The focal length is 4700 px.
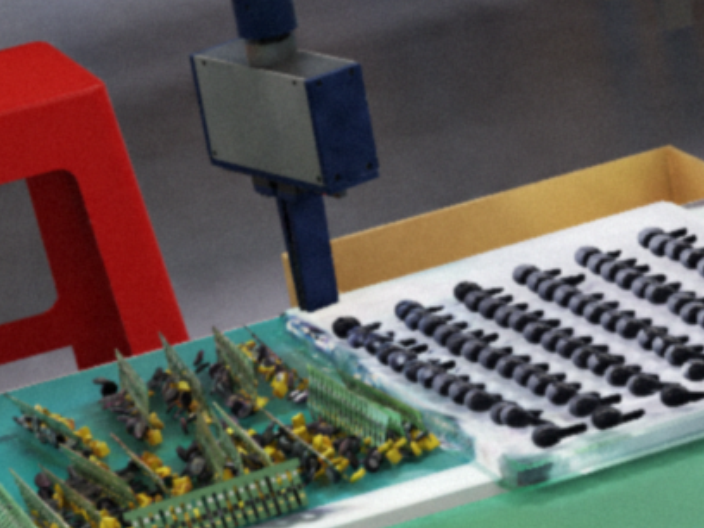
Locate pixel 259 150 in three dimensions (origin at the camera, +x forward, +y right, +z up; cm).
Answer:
(327.7, -6.4, 7.9)

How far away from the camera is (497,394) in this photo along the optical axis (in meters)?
3.123

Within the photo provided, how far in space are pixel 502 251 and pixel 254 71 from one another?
11.08 inches

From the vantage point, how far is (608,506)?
9.701 feet

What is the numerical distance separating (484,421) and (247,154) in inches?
12.56

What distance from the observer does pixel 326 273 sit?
3.310 meters

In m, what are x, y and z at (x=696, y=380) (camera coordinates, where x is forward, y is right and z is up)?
(3.086, 0.226, -0.077)

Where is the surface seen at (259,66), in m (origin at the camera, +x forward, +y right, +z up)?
(3.251, -0.064, 0.137)

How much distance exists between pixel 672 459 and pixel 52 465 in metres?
0.446

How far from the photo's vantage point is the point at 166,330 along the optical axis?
527.6 cm

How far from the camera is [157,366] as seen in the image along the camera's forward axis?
11.014ft

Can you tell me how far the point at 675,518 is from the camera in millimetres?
2917

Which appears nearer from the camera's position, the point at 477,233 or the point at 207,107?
the point at 207,107

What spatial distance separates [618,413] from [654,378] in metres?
0.058

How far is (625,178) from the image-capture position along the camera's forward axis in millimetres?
3994

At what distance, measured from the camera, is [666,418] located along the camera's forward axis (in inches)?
119.23

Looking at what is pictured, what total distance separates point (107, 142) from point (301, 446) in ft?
7.044

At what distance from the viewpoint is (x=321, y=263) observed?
10.846 ft

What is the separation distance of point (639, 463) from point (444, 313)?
333 mm
